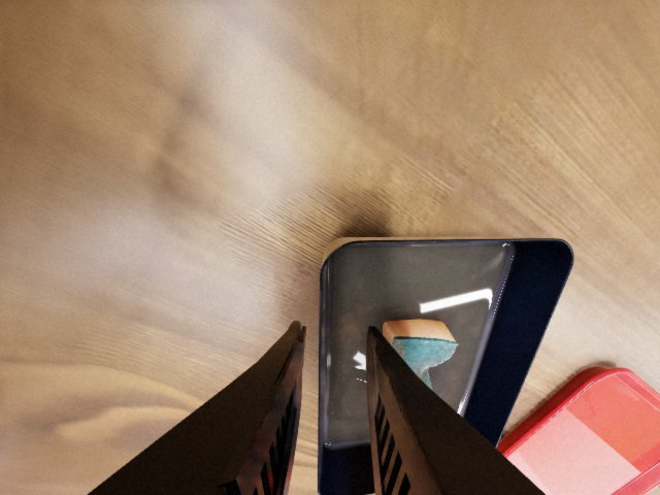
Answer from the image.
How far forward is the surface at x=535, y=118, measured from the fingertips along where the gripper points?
11.0 cm.

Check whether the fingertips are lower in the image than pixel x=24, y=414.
Nope.

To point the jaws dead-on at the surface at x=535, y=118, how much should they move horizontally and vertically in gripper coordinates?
Right by 15.2 cm / up by 11.4 cm.

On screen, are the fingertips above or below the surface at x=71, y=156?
Below.

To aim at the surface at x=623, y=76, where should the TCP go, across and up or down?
Right by 21.8 cm / up by 14.3 cm.

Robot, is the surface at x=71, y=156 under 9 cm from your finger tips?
Nope.

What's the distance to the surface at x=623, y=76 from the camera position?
15.0 cm.

